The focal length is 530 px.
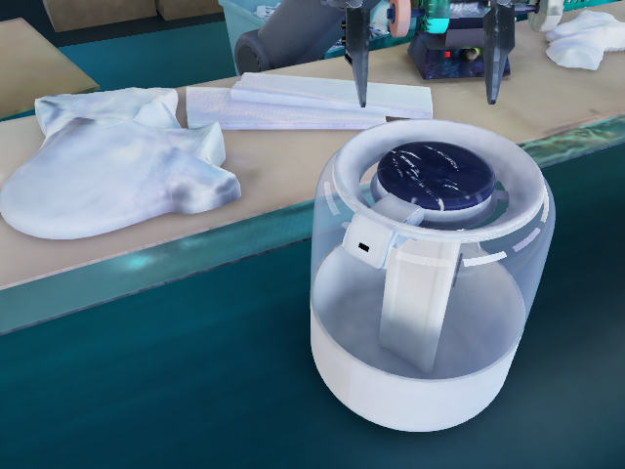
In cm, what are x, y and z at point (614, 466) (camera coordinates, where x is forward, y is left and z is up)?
(39.9, -22.6, -17.3)

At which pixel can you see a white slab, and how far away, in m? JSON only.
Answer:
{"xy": [276, 92], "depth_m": 0.806}

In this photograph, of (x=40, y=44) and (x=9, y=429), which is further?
(x=40, y=44)

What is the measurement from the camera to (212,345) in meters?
0.488

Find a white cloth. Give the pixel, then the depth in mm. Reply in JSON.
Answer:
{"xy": [569, 39], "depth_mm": 963}

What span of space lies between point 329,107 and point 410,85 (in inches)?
6.62

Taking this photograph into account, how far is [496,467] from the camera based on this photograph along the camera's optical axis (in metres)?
0.399

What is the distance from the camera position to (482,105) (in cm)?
82.2

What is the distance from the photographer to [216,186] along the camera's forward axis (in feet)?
2.055

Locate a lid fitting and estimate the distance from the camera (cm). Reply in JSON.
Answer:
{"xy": [430, 196], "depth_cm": 32.1}

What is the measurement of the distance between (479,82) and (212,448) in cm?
72.0

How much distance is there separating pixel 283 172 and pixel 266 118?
130mm

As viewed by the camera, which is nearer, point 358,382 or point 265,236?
point 358,382

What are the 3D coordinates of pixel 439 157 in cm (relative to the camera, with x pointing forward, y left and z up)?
(35.2, -8.4, 5.1)

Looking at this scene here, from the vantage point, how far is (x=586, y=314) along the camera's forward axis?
51.2 cm

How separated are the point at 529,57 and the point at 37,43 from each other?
59.70 inches

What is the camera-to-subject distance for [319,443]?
1.362ft

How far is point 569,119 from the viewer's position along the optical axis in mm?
785

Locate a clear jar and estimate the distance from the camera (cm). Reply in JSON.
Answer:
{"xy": [450, 365], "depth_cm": 34.6}

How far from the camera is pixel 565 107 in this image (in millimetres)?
812

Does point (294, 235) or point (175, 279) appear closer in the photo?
point (175, 279)
